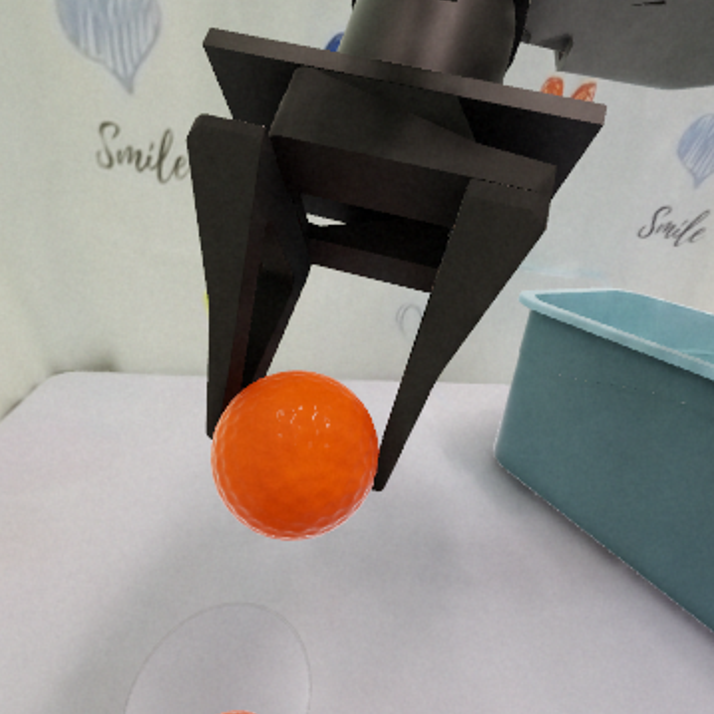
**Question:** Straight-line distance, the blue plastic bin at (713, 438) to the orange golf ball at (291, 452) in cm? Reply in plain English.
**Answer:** Looks like 30.8 centimeters.

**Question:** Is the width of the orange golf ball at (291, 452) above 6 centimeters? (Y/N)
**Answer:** N.

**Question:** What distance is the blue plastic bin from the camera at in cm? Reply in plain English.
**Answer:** It's about 25.7 centimeters away.

